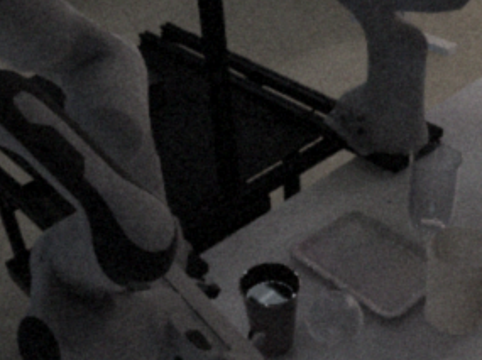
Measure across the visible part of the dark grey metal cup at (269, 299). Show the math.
Real span ≈ 14.1 cm
Edges: (269, 262), (269, 356)
Apparent span = 356 - 262 = 94 px
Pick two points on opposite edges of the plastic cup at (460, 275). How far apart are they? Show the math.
Real span ≈ 16.3 cm
Edges: (459, 334), (462, 226)
Apparent span = sqrt((462 - 459)^2 + (334 - 226)^2) = 108 px
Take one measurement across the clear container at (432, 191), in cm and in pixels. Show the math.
Real span ≈ 8.2 cm
Edges: (407, 189), (458, 193)
Apparent span = sqrt((458 - 407)^2 + (193 - 189)^2) = 51 px
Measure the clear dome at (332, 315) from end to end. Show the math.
Real span ≈ 9.1 cm
Edges: (321, 292), (347, 344)
Apparent span = sqrt((347 - 321)^2 + (344 - 292)^2) = 58 px
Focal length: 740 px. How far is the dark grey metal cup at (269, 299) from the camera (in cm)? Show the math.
Distance = focal length * real span / apparent span = 740 * 14.1 / 94 = 111.0 cm
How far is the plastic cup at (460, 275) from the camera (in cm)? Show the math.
Distance = focal length * real span / apparent span = 740 * 16.3 / 108 = 111.7 cm
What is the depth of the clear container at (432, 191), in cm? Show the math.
Distance = focal length * real span / apparent span = 740 * 8.2 / 51 = 119.0 cm
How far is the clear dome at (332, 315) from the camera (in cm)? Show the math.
Distance = focal length * real span / apparent span = 740 * 9.1 / 58 = 116.1 cm
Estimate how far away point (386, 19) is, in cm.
133.4
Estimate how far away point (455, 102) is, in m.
1.666
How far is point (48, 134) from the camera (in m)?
0.713
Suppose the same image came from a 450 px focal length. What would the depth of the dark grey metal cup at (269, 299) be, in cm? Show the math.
Distance = focal length * real span / apparent span = 450 * 14.1 / 94 = 67.5 cm
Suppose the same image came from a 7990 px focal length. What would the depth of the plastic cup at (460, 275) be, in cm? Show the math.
Distance = focal length * real span / apparent span = 7990 * 16.3 / 108 = 1205.9 cm
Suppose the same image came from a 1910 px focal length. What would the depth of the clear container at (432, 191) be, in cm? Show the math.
Distance = focal length * real span / apparent span = 1910 * 8.2 / 51 = 307.1 cm
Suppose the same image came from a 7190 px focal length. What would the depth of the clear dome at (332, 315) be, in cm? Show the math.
Distance = focal length * real span / apparent span = 7190 * 9.1 / 58 = 1128.1 cm
